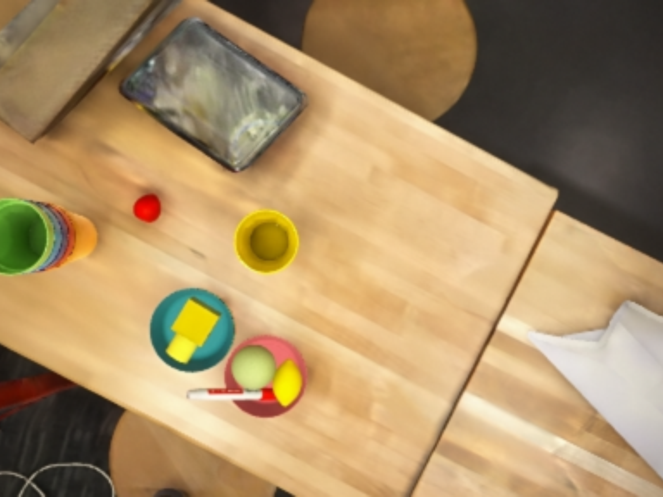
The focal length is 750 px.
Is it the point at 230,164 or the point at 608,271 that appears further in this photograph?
the point at 608,271

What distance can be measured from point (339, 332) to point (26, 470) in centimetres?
139.2

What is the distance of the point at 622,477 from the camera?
1.157m

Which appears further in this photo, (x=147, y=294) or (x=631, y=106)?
(x=631, y=106)

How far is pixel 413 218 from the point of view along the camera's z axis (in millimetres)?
1134

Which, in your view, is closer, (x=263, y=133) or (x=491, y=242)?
(x=263, y=133)

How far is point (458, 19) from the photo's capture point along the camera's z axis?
57.23 inches

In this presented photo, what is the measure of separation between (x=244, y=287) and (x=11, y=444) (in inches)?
52.44

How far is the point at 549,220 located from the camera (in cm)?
115.1

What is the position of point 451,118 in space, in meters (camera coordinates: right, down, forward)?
(0.341, -0.371, 2.142)

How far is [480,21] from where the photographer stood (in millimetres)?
2142

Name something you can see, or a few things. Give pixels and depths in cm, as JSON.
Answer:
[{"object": "green cup", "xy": [9, 235], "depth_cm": 93.8}, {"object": "dark grey tray", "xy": [247, 102], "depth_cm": 106.8}, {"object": "yellow cube", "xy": [206, 320], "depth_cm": 105.0}, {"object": "brown cardboard box", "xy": [57, 44], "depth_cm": 101.1}]

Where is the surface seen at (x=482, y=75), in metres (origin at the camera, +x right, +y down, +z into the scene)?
(0.429, -0.494, 2.145)

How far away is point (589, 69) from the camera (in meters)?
2.163

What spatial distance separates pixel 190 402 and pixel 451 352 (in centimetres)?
40.1

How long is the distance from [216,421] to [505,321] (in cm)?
46.2

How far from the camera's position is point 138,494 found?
1425 millimetres

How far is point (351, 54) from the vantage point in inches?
56.78
